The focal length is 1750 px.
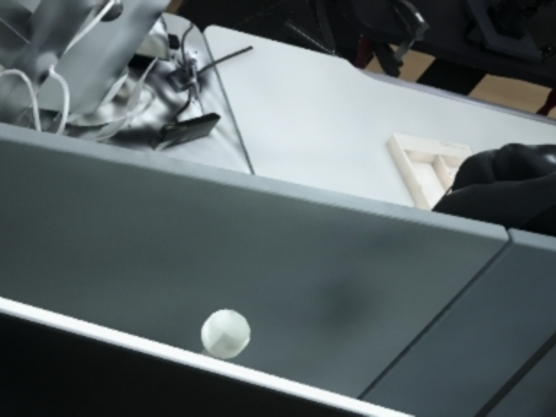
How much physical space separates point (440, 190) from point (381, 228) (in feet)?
2.877

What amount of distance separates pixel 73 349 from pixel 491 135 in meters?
1.884

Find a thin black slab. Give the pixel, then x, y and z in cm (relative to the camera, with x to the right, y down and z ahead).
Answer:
[190,133], at (-13.1, -11.1, 260.4)

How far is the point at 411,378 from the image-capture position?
7.706ft

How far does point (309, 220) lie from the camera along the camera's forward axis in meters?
2.011

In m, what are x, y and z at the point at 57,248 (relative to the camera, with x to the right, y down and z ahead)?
(-0.243, 0.044, 1.920)

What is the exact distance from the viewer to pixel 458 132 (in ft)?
10.132

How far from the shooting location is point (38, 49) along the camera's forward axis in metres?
2.027

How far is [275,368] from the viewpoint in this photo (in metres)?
2.237

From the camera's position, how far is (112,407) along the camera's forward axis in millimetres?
1420

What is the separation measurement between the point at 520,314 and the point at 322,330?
0.928 feet

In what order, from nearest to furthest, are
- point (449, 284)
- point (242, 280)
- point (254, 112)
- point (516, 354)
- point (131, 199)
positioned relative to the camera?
point (131, 199) < point (242, 280) < point (449, 284) < point (516, 354) < point (254, 112)

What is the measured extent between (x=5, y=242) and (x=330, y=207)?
37.6cm

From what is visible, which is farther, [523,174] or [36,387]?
[523,174]

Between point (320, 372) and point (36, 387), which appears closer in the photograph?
point (36, 387)

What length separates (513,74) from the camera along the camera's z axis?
3.302m

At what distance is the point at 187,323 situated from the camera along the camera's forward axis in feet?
6.900

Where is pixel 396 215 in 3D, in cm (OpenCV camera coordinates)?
(13.9, 0.8, 205.5)
